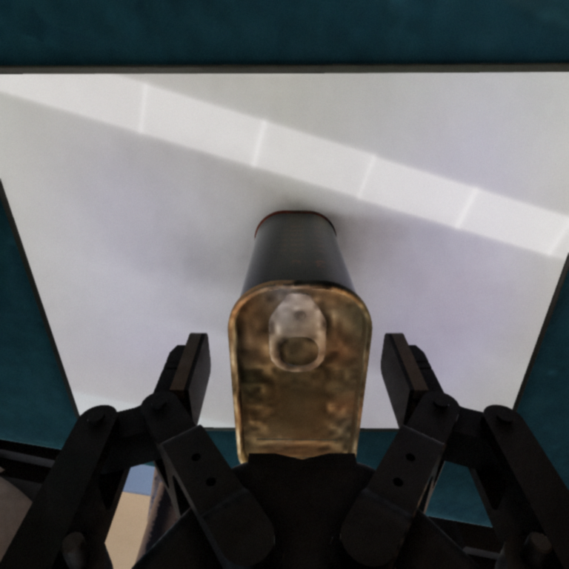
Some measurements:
From the lens, the spot at (238, 16) is about 0.174 m away.
Measured from the camera, the spot at (319, 315) is 0.138 m away.
The picture puts the spot at (454, 229) at a depth of 0.214 m.
Looking at the spot at (201, 347) and the spot at (82, 109), what sits nearer the lens is the spot at (201, 347).
The 3D distance between the spot at (319, 315) and the spot at (454, 229) comes to 0.116 m.
Measured from the camera, the spot at (290, 350) is 0.147 m away.
The spot at (543, 539) is at a depth of 0.094 m.
Measured point to point, the spot at (238, 16) and the spot at (290, 350) are 0.144 m apart.
